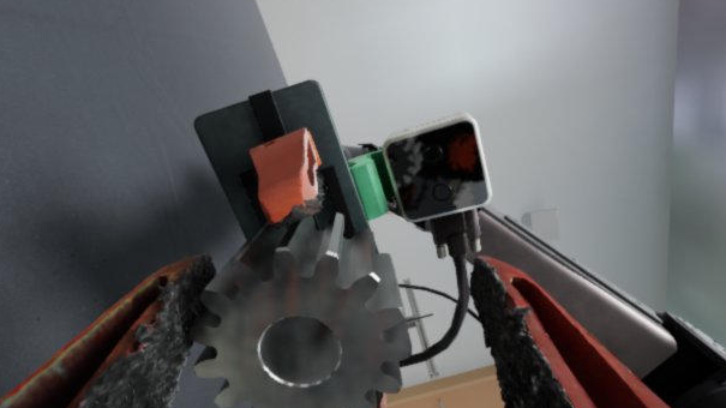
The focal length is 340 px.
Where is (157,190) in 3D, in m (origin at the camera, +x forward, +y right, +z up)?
(0.261, -0.160, 0.011)

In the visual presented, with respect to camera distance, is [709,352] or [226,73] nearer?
[709,352]

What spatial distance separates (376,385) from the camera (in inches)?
2.57

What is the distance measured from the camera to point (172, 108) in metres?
0.319

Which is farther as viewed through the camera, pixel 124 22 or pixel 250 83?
pixel 250 83

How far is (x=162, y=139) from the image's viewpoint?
0.288m

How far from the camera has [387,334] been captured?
66 millimetres

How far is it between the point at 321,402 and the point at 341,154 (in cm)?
9.7

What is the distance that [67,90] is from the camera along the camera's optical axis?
0.679 ft

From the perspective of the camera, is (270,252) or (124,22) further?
(124,22)

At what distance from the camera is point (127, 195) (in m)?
0.229

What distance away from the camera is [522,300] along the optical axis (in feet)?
0.206

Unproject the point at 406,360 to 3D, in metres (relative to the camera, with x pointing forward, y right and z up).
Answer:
(0.209, 0.027, -0.098)

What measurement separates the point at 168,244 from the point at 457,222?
0.700 feet

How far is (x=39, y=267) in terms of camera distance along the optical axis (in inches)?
6.22

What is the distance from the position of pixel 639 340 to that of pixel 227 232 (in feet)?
1.575

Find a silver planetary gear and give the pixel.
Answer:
(300, 342)

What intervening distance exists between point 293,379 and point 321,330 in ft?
0.054
